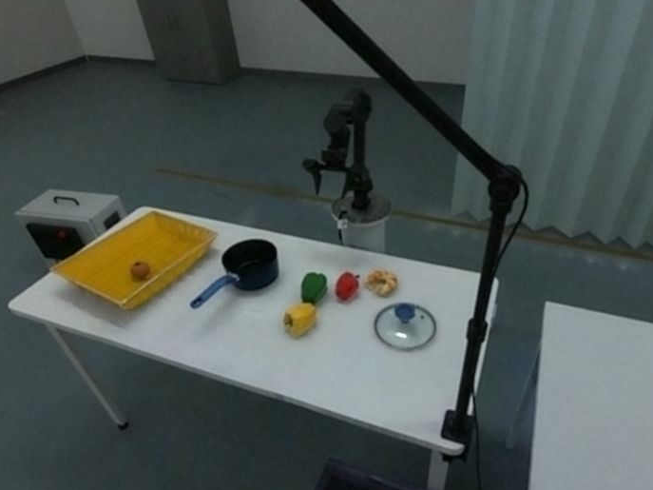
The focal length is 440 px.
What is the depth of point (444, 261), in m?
2.62
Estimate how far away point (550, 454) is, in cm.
93.7
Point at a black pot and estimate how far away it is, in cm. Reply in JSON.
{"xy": [250, 256], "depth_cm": 146.3}
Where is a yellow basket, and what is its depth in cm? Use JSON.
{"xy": [162, 254], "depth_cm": 150.8}
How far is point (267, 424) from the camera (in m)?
1.84
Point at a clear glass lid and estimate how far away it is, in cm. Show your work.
Position in the image: (419, 322)
Edge pixels: (373, 326), (436, 326)
Span in the image = 436 - 373 = 63 px
Physical span ≈ 17.2 cm
Distance = focal length × physical span / span in the image = 440 × 17.2 / 63 = 120.1 cm
